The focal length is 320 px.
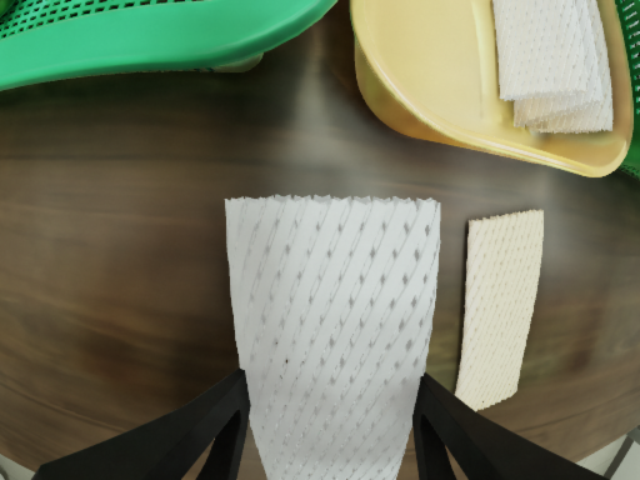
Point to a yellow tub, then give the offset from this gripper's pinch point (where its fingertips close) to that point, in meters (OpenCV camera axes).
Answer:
[434,80], offset (0.061, -0.141, 0.058)

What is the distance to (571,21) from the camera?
0.346 ft

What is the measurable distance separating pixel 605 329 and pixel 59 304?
1.452ft

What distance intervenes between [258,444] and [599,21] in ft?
0.933

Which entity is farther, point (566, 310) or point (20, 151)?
point (566, 310)

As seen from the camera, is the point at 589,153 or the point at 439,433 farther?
the point at 589,153

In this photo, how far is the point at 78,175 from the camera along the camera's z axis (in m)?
0.153

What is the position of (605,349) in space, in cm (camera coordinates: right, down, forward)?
(27.4, 10.5, 20.7)

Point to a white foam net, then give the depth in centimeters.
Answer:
(354,339), 8.8 centimeters

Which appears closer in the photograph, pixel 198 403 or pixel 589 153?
pixel 198 403

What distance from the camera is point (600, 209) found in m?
0.183

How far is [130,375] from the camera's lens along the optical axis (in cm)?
17.5

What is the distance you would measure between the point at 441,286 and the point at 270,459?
0.133 m

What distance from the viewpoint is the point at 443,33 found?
6.08 inches

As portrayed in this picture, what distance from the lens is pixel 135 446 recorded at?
4.6 cm

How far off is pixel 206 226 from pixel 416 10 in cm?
17.7

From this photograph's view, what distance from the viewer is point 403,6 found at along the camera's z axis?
15.0 cm

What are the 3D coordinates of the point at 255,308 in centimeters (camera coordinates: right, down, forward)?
(-1.9, 2.0, 8.9)

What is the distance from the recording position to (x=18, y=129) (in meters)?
0.143
